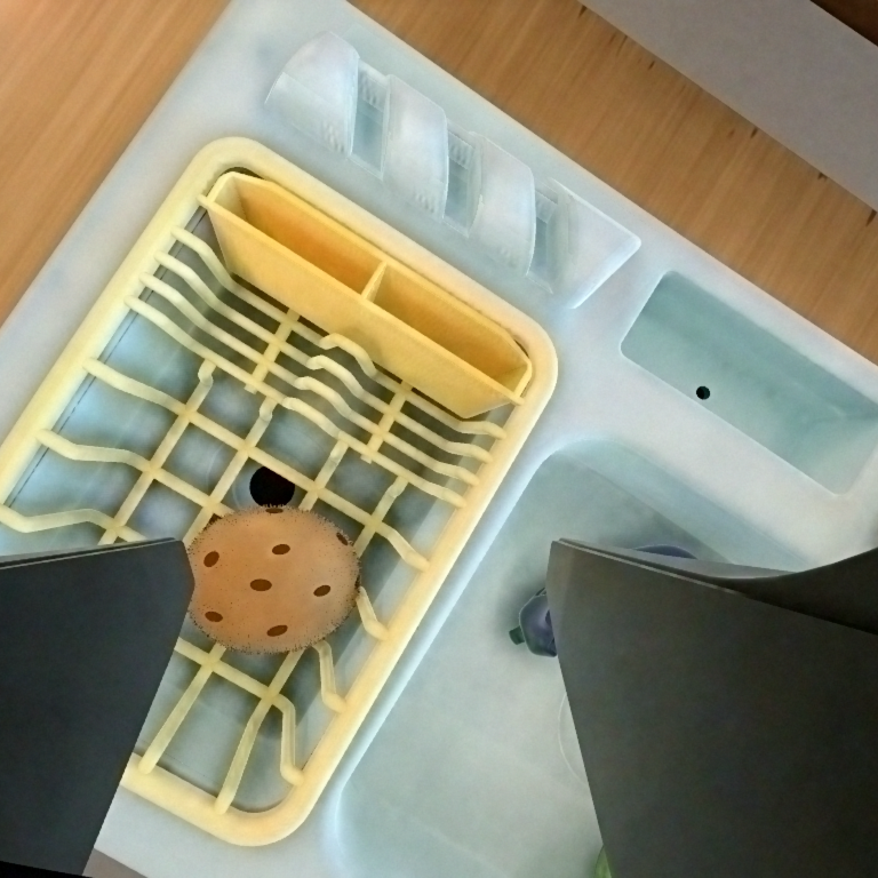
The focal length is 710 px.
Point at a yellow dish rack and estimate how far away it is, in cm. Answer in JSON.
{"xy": [448, 313], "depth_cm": 22.7}
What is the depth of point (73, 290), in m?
0.21
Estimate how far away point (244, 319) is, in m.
0.25
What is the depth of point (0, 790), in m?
0.07
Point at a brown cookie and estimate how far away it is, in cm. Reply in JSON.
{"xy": [287, 563], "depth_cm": 23.4}
